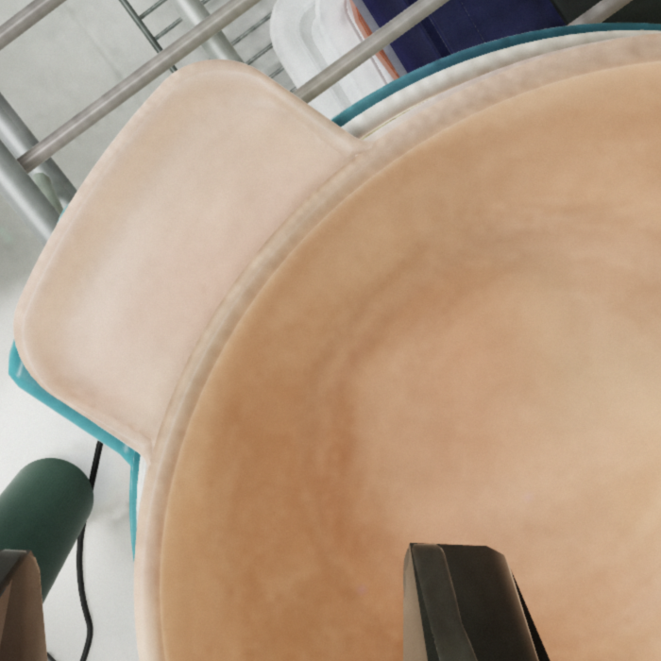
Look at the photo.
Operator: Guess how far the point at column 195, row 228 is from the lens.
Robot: ~87 mm
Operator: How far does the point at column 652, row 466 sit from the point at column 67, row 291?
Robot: ~106 mm
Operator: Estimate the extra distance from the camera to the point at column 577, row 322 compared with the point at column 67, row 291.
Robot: ~56 mm
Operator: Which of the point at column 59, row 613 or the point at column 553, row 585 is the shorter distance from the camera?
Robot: the point at column 553, row 585
